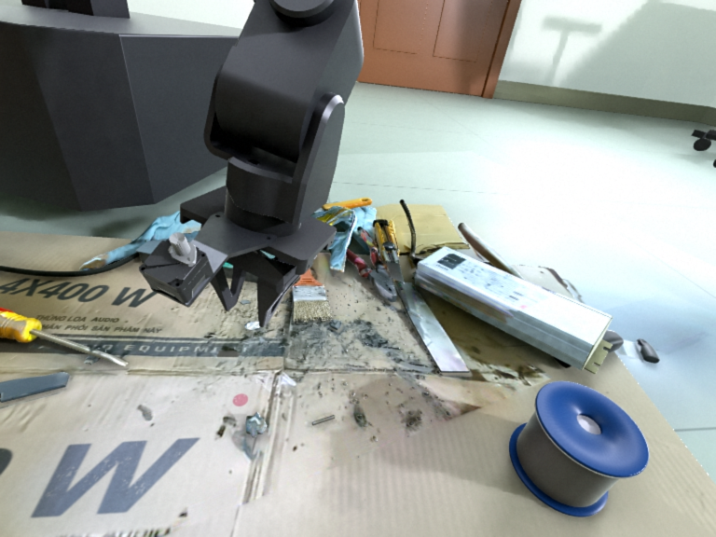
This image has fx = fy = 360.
Operator: i need the depth for the hammer at (499, 259)
Robot: Approx. 53.3 centimeters.
Operator: The orange handled paint brush at (313, 308) is less than 17 centimeters from camera, true? True or false?
Robot: False.
Operator: distance from camera to the point at (318, 463)?
Robot: Approx. 27.8 centimeters.
Operator: Estimate the true distance between the orange handled paint brush at (313, 308) and the white electronic box at (500, 303).
Robot: Approx. 21.0 centimeters.
Operator: Estimate the distance between the camera and the yellow box cutter at (389, 250).
Robot: Approx. 49.3 centimeters.
